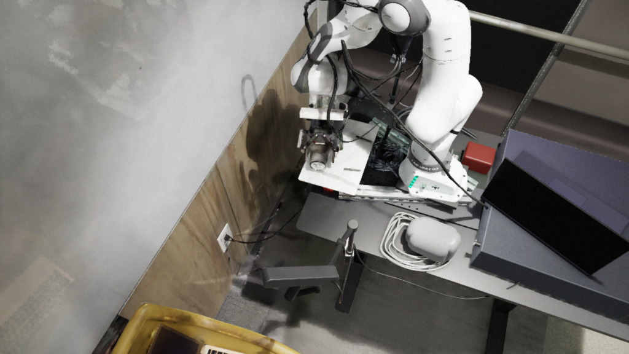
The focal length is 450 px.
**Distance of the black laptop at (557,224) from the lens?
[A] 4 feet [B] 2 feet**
[A]

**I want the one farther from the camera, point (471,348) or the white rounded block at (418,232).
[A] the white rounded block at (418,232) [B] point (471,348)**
[B]

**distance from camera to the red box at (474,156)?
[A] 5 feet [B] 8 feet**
[A]

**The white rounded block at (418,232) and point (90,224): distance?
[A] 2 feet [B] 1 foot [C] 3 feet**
[C]

